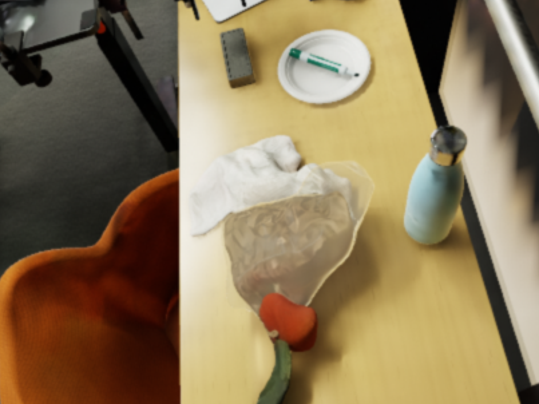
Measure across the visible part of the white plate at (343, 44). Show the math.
Physical size ≈ 17.2 cm
Edge pixels: (278, 66), (370, 66)
Apparent size = 370 − 278 = 92 px
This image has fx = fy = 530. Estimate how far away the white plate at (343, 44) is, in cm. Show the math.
Distance from the camera = focal length × physical size / apparent size = 530 × 17.2 / 92 = 99.1 cm
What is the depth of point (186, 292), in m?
0.855
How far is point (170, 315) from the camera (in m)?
1.162
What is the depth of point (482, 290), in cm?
75.5
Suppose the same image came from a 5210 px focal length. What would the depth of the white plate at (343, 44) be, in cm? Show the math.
Distance from the camera = focal length × physical size / apparent size = 5210 × 17.2 / 92 = 974.0 cm
